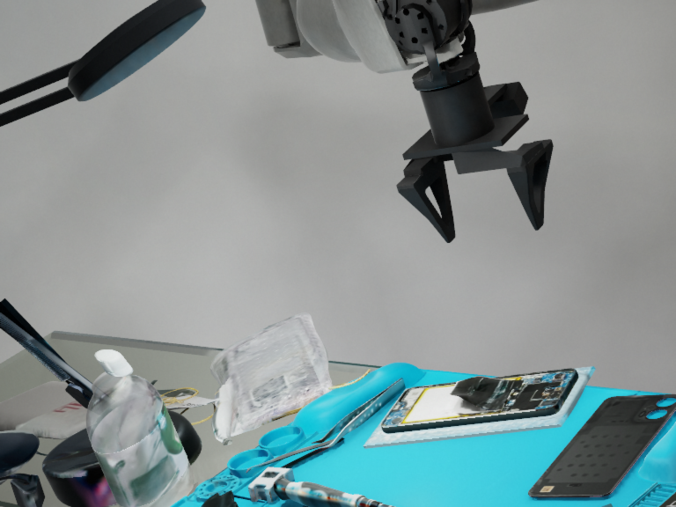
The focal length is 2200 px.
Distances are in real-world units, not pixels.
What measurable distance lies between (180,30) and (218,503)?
1.351ft

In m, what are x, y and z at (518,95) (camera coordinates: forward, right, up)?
(2.076, 0.170, 0.149)

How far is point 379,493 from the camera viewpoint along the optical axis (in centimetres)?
185.6

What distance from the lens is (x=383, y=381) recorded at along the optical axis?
2.042 metres

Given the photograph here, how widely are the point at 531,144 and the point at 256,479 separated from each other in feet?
1.294

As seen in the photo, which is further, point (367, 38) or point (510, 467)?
point (367, 38)

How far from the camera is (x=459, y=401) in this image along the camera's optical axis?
1949mm

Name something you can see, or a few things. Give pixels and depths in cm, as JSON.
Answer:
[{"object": "black desk lamp", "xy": [120, 51], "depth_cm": 173.2}, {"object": "black phone back panel", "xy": [617, 415], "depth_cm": 184.6}]

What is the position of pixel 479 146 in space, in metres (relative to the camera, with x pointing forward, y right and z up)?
(1.980, 0.127, 0.096)

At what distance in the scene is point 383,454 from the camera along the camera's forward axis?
1926 mm

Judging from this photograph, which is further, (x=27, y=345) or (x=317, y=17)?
(x=317, y=17)

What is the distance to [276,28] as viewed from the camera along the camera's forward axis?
2362mm

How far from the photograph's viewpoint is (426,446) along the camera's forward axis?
1913mm

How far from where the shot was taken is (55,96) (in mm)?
1856

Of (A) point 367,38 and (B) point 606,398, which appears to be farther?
(A) point 367,38

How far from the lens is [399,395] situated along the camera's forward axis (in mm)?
2036

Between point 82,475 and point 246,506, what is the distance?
0.182 meters

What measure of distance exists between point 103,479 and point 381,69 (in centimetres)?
46.0
